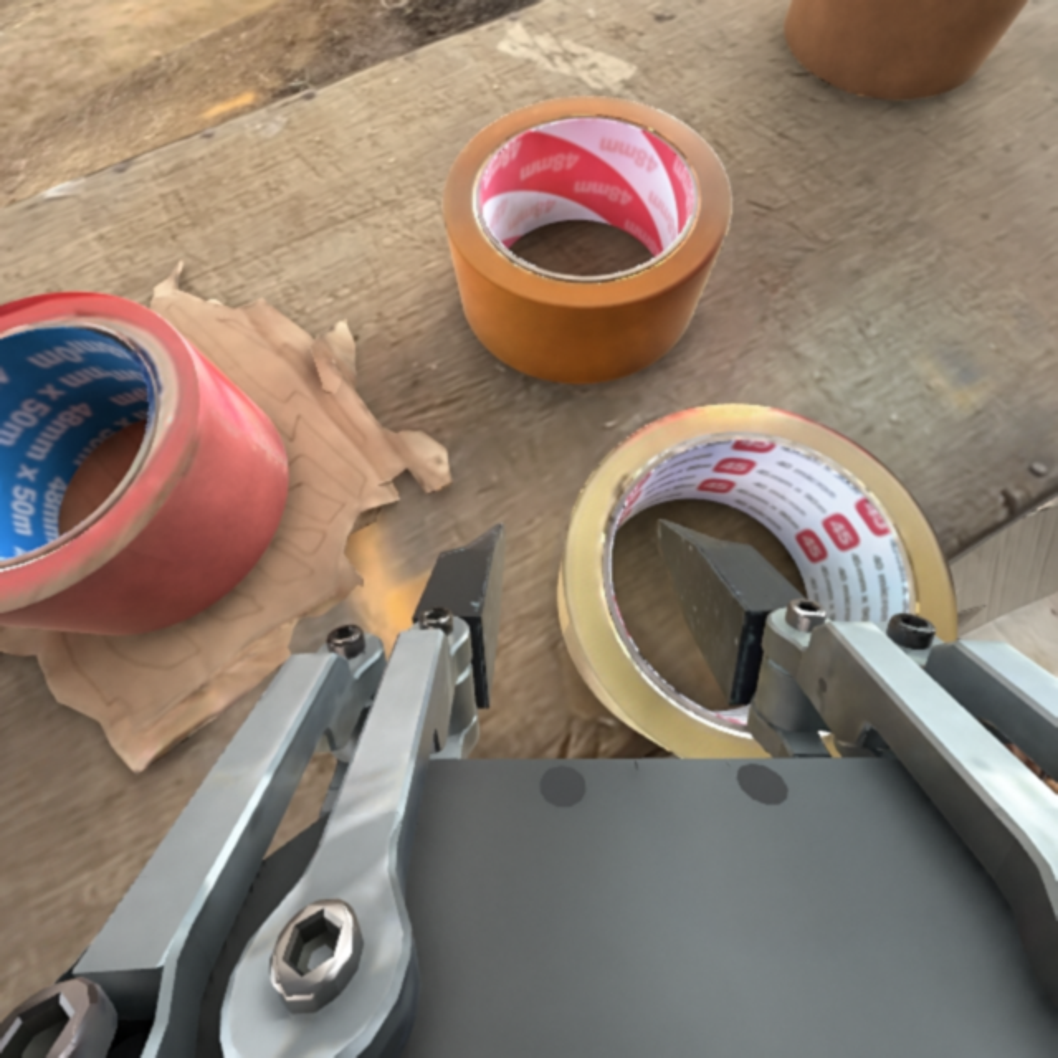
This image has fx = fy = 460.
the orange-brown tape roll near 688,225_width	95 millimetres
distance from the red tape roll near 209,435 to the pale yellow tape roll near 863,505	185 millimetres
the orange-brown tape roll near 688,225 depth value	161 millimetres
